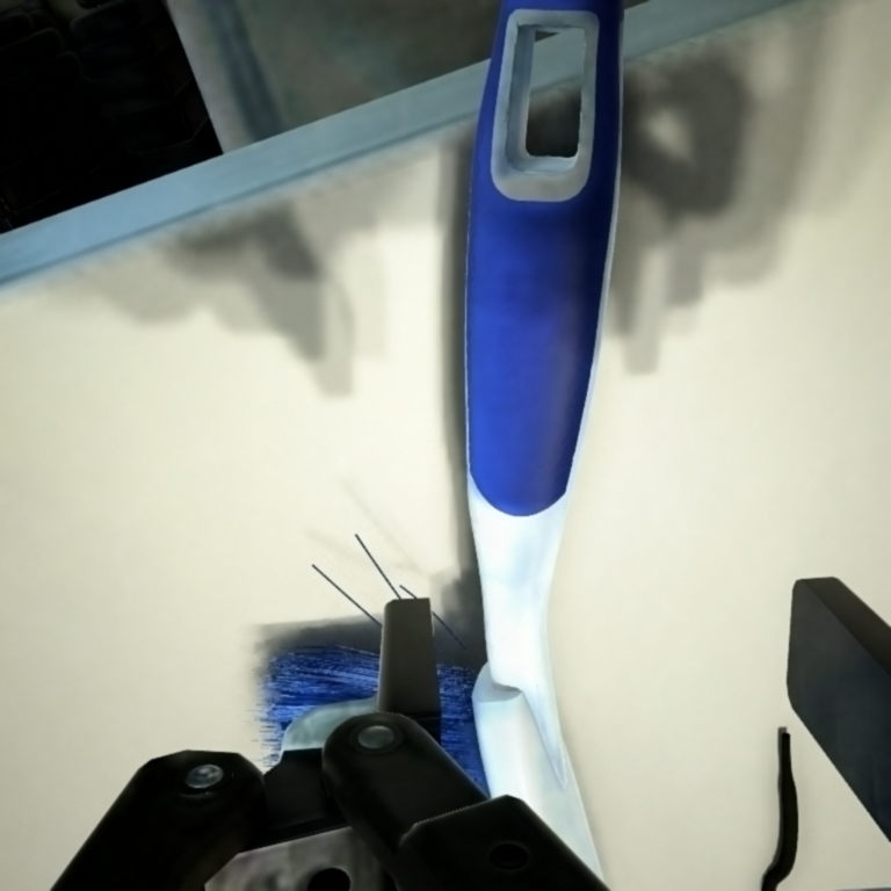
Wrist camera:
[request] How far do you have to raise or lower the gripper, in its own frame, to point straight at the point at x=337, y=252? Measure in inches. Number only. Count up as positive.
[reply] 2.2
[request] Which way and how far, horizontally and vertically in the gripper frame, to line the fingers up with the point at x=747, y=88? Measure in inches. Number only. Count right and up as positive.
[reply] (1.4, 3.4)
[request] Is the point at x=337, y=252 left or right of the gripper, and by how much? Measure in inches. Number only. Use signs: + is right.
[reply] -1.7
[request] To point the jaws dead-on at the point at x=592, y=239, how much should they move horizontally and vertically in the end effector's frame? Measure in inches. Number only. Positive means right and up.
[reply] (0.1, 2.4)
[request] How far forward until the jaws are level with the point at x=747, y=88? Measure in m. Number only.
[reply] 0.057
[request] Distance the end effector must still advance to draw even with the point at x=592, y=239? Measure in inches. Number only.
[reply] 1.3
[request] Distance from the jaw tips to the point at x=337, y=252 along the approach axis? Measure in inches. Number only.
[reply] 2.4
